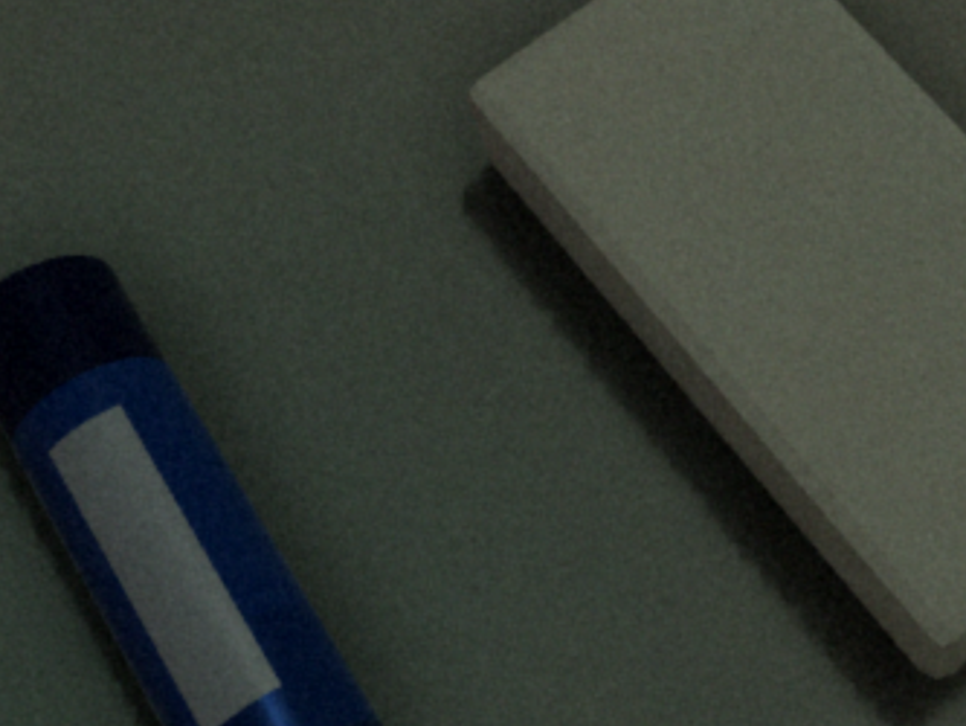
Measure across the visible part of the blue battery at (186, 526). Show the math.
Actual span ≈ 1.4 cm
Edges: (84, 582), (246, 495)
Span in the image = sqrt((246 - 84)^2 + (582 - 495)^2) = 184 px
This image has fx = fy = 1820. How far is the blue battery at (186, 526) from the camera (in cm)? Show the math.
Distance = focal length * actual span / span in the image = 1820 * 1.4 / 184 = 13.8 cm
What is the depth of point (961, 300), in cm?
14.4
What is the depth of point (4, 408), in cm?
14.8
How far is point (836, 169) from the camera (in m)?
0.149
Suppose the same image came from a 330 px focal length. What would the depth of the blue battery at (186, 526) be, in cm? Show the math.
Distance = focal length * actual span / span in the image = 330 * 1.4 / 184 = 2.5 cm
